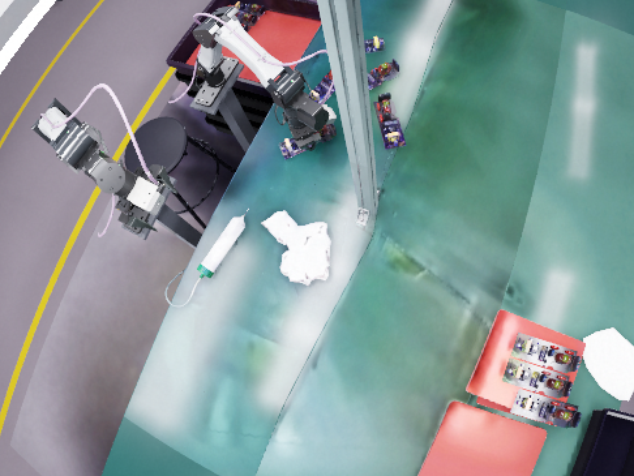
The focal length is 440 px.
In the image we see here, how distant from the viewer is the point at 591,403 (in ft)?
3.009

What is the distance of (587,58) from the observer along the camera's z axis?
1.214m

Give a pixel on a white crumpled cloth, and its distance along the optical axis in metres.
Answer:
[313, 256], 1.139 metres

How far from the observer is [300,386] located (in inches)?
42.14

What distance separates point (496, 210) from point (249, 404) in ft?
2.755

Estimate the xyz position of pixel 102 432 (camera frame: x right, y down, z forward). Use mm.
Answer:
(-1076, 975, 1854)

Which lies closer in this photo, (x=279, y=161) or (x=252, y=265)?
(x=252, y=265)

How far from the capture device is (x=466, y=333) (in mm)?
1040

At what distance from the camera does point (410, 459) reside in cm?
96.9

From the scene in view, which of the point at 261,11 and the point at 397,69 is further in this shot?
the point at 261,11

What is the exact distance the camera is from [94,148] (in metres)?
0.754

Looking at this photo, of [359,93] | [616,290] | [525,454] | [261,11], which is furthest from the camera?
[261,11]

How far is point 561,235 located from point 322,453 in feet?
2.810

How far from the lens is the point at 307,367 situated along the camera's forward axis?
3.553ft

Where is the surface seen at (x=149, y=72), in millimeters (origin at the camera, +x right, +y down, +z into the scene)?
(-1083, -1027, 2492)

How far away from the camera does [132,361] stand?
1940 millimetres

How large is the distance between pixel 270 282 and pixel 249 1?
137.6 centimetres

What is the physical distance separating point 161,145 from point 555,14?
166.2 centimetres
